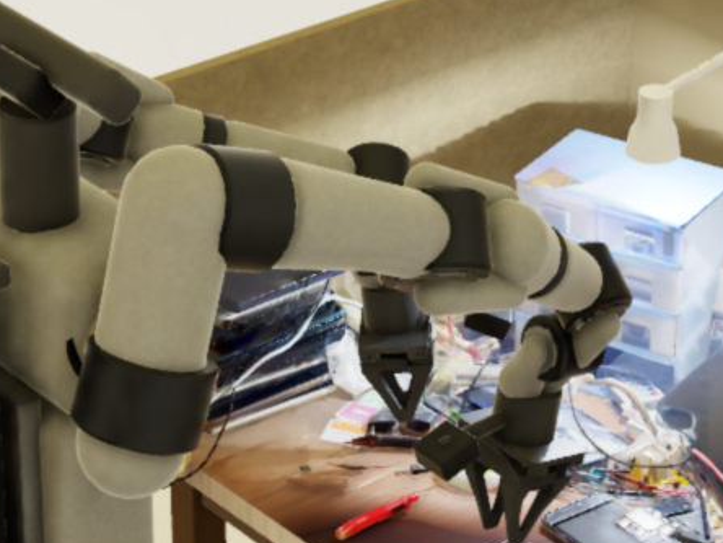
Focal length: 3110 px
Between the drawer located at [613, 233] and pixel [474, 222], the one that comes first in depth is pixel [474, 222].
The range from the camera to pixel [660, 111] is 9.4 ft.
The camera's distance to pixel [365, 405] is greater than its distance to pixel [80, 398] by 2.7 ft.
The depth of pixel [355, 338] is 10.2 ft.
Pixel [199, 496] appears at a camera distance of 10.0 ft.
Along the camera's viewing axis, pixel [541, 263] is 7.9 ft out.
Measured in 3D, the distance from the drawer located at [613, 233] to pixel [365, 405] is 1.0 ft.
